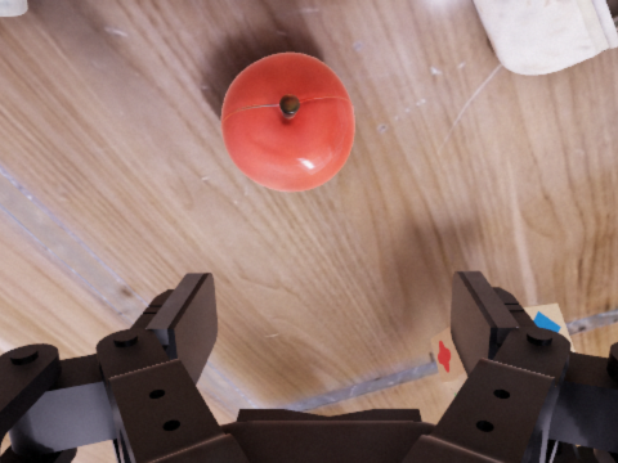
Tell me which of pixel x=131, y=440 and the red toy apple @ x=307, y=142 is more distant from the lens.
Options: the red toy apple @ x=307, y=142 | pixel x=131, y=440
the red toy apple @ x=307, y=142
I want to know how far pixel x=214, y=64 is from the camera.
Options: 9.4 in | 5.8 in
9.4 in
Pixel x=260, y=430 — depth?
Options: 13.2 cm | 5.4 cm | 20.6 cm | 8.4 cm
8.4 cm
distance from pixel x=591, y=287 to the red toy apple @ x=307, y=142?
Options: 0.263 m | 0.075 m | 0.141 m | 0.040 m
0.263 m
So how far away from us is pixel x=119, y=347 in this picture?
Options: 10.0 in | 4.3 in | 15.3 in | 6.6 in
4.3 in
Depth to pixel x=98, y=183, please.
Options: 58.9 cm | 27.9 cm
27.9 cm
